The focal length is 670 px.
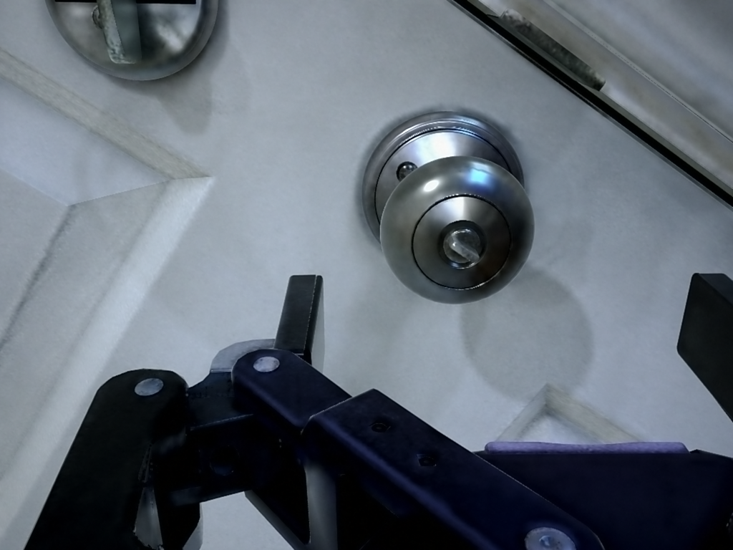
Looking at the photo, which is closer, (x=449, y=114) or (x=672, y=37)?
(x=672, y=37)

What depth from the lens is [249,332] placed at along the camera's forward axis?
304 millimetres

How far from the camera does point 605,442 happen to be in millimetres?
340

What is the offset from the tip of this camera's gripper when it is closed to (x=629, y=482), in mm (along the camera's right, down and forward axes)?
(3, 23, -81)

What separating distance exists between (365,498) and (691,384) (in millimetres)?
266

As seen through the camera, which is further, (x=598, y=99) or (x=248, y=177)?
(x=598, y=99)

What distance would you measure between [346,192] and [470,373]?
103mm

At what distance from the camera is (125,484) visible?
0.09 meters

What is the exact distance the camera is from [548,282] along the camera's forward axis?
0.29 m

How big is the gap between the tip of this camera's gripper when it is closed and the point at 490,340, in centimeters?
13.8

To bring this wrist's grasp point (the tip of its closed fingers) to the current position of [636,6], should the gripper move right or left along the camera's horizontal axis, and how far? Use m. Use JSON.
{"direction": "right", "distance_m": 0.060}

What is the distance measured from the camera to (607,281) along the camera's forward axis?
294 mm

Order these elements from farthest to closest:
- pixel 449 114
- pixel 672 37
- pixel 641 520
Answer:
pixel 449 114 → pixel 672 37 → pixel 641 520

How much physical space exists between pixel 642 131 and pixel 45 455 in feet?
1.07

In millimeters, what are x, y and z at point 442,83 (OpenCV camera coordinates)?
(29, -75, 262)

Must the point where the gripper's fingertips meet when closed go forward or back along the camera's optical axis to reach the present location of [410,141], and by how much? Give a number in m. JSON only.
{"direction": "forward", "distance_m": 0.090}

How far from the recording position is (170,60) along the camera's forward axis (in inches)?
9.86

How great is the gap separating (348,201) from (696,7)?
143 millimetres

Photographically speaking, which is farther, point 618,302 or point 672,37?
point 618,302

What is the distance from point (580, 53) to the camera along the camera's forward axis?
25.3cm

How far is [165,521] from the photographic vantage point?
0.11m

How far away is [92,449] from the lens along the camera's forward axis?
93 millimetres

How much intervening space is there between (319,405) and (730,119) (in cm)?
21.2

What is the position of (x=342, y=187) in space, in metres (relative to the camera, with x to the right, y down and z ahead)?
(-0.010, -0.036, 0.278)

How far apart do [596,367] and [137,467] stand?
0.26 m

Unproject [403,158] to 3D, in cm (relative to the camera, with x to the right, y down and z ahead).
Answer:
(1.4, -4.6, 26.4)

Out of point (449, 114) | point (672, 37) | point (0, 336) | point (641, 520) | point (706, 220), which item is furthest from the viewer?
point (0, 336)
